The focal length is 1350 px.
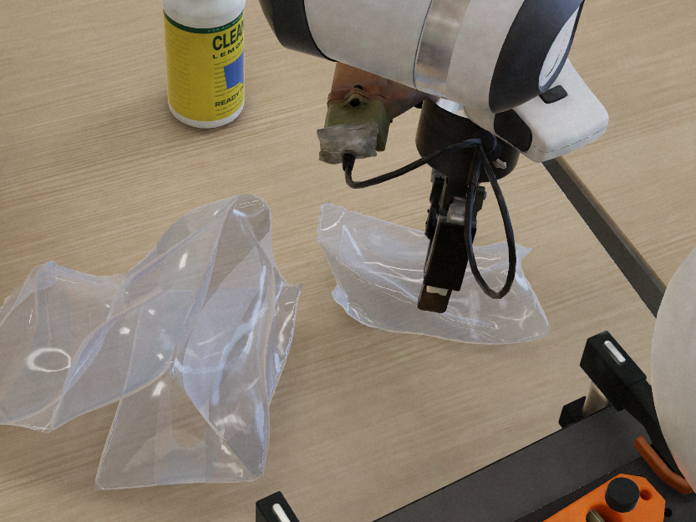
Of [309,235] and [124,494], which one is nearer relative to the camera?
[124,494]

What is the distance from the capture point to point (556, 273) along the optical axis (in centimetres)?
109.0

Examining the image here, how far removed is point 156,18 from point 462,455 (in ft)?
1.778

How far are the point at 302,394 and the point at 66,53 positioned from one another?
0.432 m

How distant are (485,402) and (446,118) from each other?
8.90 inches

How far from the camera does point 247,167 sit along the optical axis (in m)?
1.148

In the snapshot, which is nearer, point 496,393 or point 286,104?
point 496,393

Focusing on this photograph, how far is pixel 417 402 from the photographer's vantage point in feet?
3.276

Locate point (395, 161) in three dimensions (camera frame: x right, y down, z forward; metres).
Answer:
(0.041, -0.085, 1.163)

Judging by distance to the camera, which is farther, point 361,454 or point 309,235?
point 309,235

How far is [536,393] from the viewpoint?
1010mm

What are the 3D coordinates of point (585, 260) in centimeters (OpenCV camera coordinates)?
(19.3, -0.1, 110.1)

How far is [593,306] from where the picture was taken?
1069mm

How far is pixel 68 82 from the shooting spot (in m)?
1.206

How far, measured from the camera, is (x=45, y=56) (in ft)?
4.024

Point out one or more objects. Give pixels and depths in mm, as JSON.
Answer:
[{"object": "white spray bottle", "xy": [194, 48], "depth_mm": 1106}, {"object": "plastic air pillow bag", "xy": [179, 313], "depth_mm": 880}]

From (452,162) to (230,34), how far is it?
27.6cm

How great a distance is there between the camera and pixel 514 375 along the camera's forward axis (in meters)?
1.020
